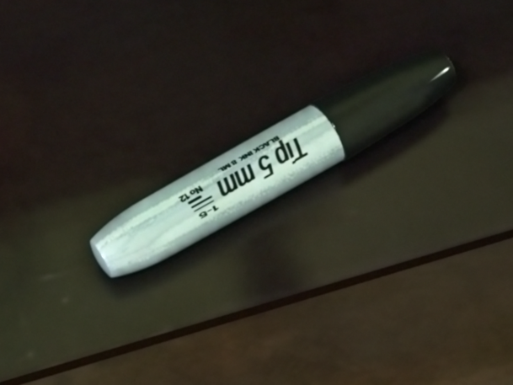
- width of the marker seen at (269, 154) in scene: 0.020 m
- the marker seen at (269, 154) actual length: 0.088 m
